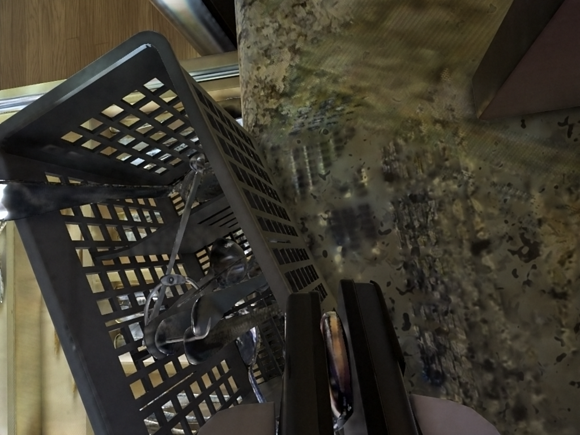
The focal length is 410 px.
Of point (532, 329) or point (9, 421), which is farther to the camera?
point (9, 421)

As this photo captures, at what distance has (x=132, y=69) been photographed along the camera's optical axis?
0.597ft

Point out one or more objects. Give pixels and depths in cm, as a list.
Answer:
- gray cutlery basket [26,157]: 19.6 cm
- metal utensil [50,195]: 18.0 cm

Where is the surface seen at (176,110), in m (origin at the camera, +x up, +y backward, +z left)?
(0.061, -0.231, 0.065)

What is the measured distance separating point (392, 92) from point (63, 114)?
0.210 meters

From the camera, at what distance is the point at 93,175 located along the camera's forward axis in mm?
240

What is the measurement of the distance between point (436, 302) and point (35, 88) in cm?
46.9

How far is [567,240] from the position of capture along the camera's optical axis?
26.1 cm

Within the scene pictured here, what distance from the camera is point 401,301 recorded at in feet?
0.920

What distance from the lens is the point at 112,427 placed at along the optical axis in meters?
0.165

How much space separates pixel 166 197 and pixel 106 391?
0.561 feet

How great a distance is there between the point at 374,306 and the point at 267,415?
0.027 metres

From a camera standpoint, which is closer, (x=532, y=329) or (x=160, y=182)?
(x=532, y=329)

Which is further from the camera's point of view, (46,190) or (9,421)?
(9,421)

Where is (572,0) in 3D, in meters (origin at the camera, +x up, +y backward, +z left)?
(0.077, -0.144, -0.100)

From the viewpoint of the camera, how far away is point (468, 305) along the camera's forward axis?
27.1cm

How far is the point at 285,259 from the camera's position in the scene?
0.665 feet

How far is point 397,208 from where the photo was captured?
0.285m
